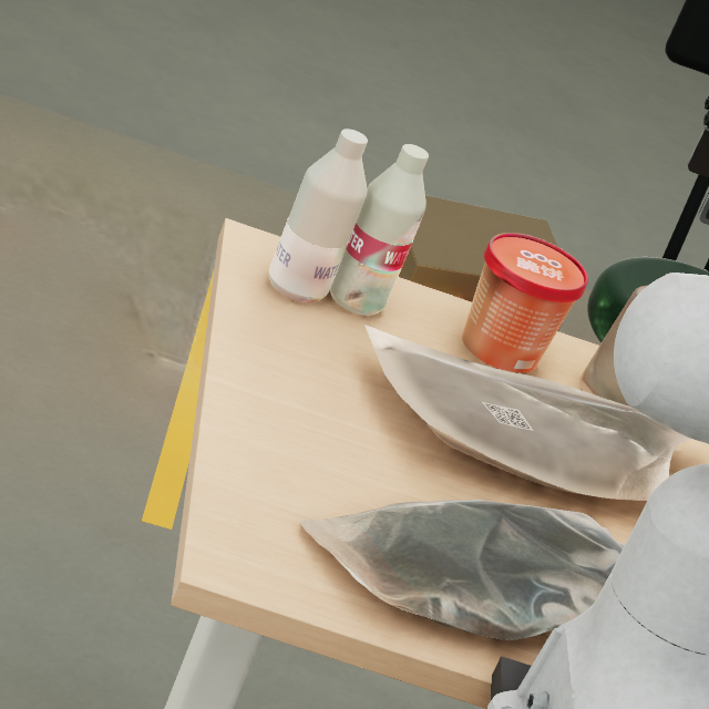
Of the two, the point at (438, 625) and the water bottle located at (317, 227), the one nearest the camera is the point at (438, 625).
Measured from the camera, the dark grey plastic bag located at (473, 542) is six feet away.
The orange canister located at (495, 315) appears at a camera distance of seven feet.
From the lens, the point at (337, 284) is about seven feet away.
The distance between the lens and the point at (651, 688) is five feet.
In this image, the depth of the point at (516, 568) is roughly six feet.
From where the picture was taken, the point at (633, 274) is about nine feet away.
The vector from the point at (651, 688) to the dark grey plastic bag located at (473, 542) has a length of one foot.
